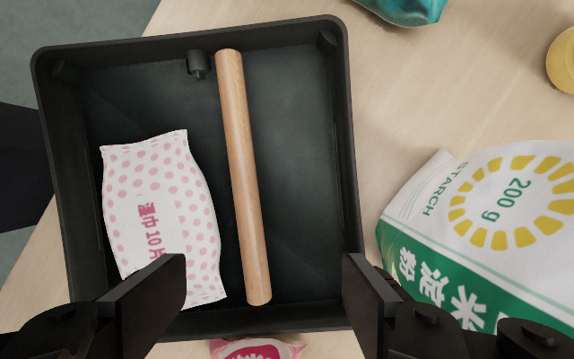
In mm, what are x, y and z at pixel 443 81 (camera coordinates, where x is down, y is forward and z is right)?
(-98, 239, 156)

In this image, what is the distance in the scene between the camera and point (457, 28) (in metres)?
0.23

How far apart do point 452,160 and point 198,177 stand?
229mm

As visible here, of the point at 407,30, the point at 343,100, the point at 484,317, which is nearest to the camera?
the point at 484,317

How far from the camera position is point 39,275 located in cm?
26.5

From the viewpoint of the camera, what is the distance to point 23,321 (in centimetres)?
26.9

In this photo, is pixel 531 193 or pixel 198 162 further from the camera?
pixel 198 162

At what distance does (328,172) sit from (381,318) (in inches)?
7.38

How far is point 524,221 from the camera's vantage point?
0.12 metres

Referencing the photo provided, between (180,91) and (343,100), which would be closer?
(343,100)

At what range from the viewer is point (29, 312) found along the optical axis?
0.27 metres

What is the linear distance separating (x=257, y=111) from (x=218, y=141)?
0.05 m

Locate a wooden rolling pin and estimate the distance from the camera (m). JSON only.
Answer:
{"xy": [232, 120], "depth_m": 0.218}

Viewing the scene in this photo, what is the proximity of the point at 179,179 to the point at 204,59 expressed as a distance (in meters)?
0.12

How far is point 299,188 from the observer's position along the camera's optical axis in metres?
0.24

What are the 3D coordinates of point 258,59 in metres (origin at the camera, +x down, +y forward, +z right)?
(-0.118, 0.236, -0.028)

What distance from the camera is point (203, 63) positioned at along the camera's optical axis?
0.744 feet

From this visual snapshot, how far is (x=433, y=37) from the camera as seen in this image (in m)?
0.24
